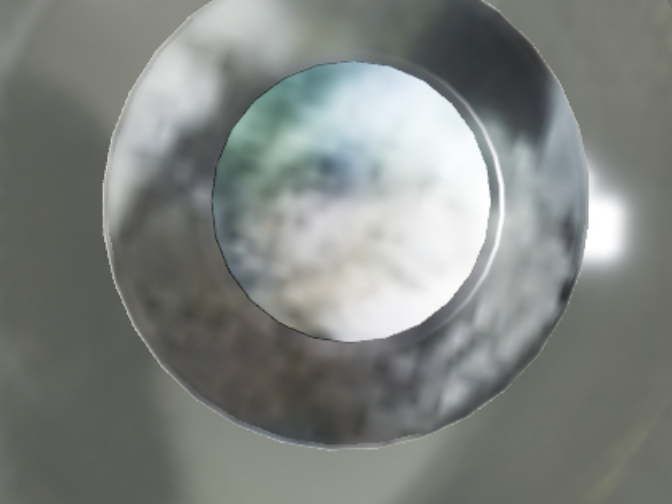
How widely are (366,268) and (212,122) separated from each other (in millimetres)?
22

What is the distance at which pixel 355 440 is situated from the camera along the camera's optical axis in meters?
0.143

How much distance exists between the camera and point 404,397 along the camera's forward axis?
0.142 metres

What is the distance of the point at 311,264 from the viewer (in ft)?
0.454

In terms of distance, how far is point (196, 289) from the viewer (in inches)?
5.52

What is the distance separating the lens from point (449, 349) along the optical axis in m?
0.141

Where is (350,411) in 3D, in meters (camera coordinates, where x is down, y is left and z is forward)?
(0.017, -0.002, 0.142)

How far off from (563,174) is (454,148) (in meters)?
0.013

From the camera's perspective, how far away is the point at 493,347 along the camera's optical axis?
0.466 feet

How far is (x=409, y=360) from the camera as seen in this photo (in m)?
0.141

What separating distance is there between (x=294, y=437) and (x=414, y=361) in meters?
0.016

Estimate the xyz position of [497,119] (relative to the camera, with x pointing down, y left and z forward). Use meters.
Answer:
(-0.014, -0.017, 0.140)

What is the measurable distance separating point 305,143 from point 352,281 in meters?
0.015

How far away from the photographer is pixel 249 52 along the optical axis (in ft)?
0.459

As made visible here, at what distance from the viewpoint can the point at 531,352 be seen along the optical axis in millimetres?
143

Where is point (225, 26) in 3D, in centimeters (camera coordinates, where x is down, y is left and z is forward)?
(-2.4, 1.2, 14.1)

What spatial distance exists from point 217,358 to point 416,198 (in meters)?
0.027
